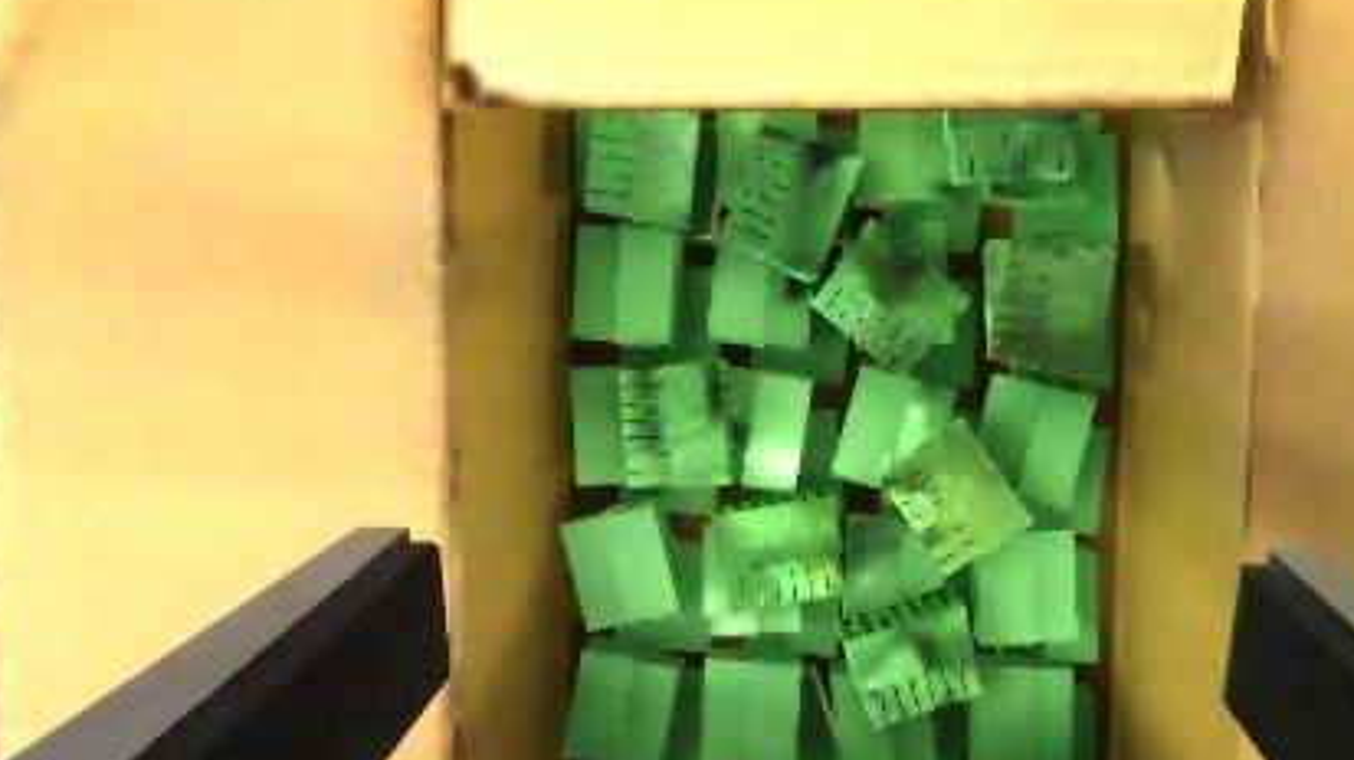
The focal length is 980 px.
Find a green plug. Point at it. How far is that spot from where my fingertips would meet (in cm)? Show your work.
Where the fingertips would meet: at (833, 619), depth ≈ 8.0 cm
Green plug: at (903, 637), depth ≈ 19.9 cm
Ahead = object depth - fingertip depth = 19.9 - 8.0 = 11.9 cm
Right of the fingertips ≈ 1.6 cm
Down from the fingertips ≈ 2.6 cm
Straight-line distance = √(ahead² + right² + down²) = √(11.9² + 1.6² + 2.6²) = 12.3 cm
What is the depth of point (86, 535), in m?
0.15
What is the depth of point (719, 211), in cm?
22.8
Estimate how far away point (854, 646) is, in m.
0.20
